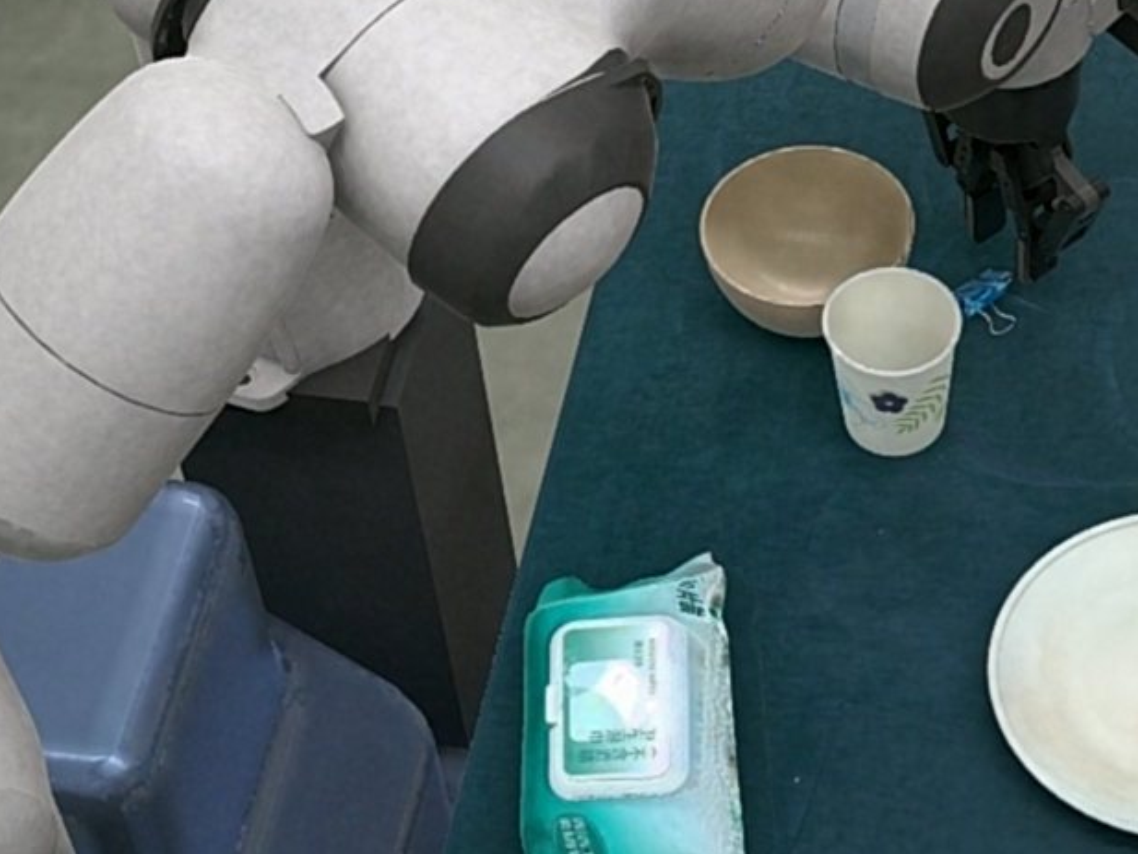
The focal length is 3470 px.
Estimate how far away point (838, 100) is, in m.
2.02
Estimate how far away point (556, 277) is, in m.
1.29
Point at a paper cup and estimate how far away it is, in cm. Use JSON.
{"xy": [891, 379], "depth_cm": 178.9}
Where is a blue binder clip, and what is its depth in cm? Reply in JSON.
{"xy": [985, 283], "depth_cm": 190.9}
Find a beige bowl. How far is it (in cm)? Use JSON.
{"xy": [777, 242], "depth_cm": 193.5}
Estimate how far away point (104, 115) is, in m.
1.26
